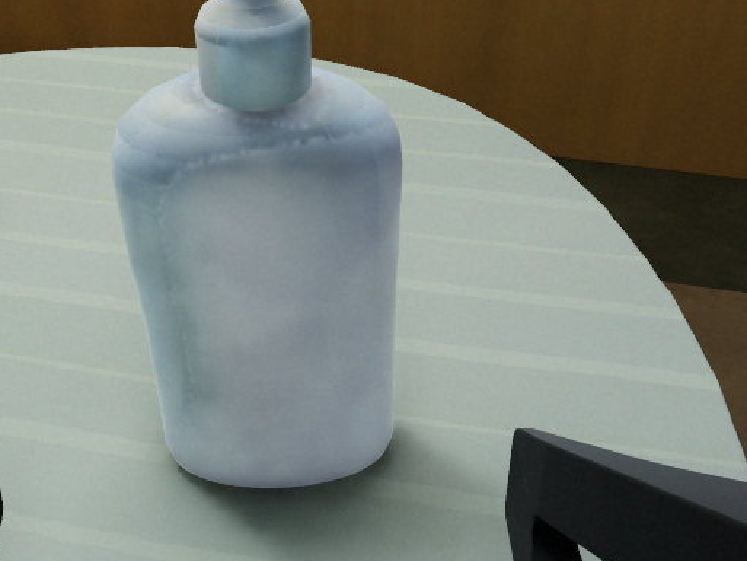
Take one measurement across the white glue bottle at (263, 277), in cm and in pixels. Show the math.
Real size ≈ 4.3 cm
Edges: (134, 281), (397, 274)
Apparent size = sqrt((397 - 134)^2 + (281 - 274)^2) = 263 px
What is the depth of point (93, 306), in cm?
22.0
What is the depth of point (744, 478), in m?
0.17
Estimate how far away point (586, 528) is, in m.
0.10
